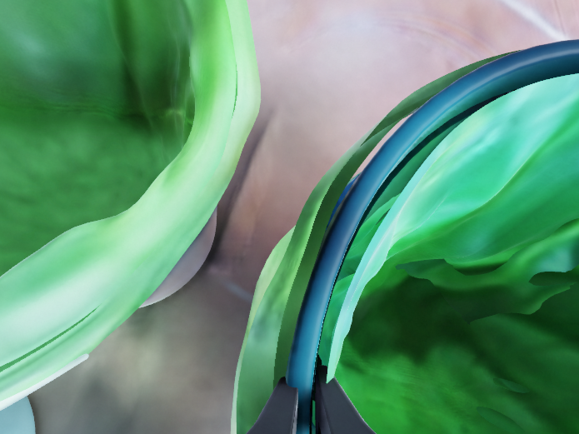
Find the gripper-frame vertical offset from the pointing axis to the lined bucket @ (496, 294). 3.5 inches down.
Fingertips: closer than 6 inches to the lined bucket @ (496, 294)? Nope.
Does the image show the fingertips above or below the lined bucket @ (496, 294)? Below.
